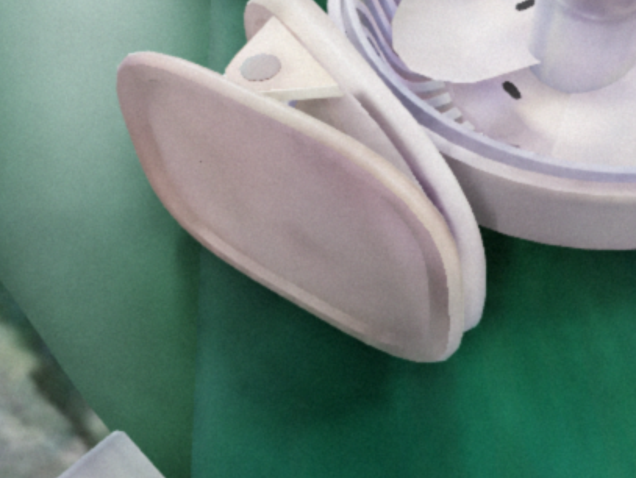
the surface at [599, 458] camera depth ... 252 millimetres
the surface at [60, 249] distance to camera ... 297 millimetres
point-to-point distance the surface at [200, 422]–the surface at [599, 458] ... 107 millimetres
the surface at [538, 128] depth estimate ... 287 millimetres
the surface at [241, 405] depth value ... 264 millimetres
